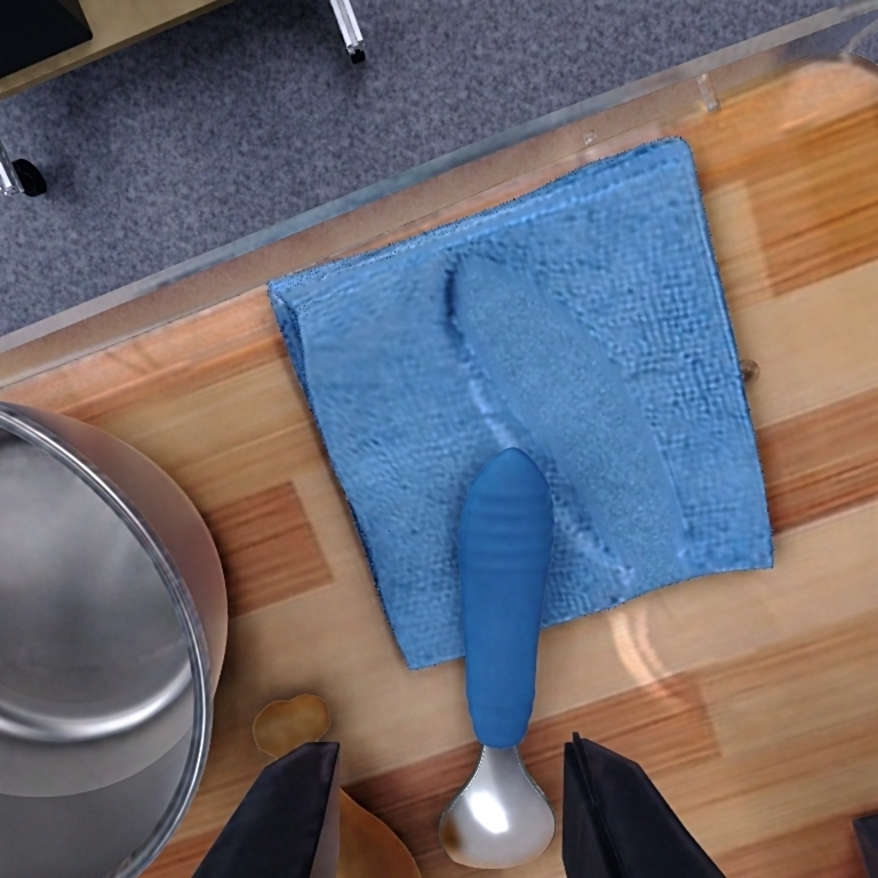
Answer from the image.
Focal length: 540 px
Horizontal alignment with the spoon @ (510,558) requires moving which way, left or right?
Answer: The spoon @ (510,558)? right.
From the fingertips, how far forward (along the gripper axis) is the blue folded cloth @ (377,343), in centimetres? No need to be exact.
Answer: 5 cm forward.
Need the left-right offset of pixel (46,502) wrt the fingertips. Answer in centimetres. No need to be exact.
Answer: Roughly 11 cm left.
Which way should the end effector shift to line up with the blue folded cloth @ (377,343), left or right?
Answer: left
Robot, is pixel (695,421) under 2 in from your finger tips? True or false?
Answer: False.
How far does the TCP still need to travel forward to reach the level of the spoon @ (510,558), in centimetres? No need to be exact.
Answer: That'd be 4 cm.
